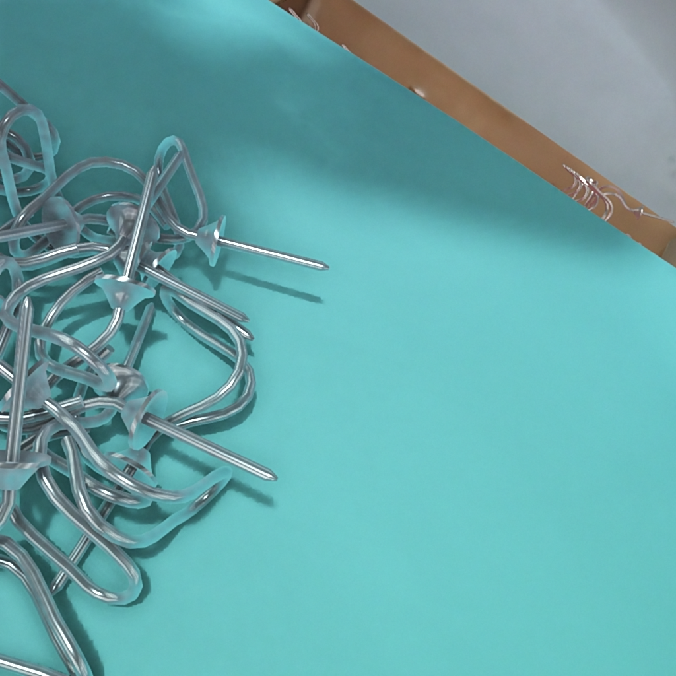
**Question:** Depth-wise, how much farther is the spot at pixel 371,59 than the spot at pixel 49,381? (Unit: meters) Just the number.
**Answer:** 0.776

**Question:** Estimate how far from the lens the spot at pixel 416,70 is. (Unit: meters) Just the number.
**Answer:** 0.907

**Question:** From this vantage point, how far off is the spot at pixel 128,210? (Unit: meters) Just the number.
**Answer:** 0.171

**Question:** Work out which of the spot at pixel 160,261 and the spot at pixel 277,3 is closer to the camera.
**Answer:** spot at pixel 160,261

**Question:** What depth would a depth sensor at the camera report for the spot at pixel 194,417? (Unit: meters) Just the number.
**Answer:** 0.168

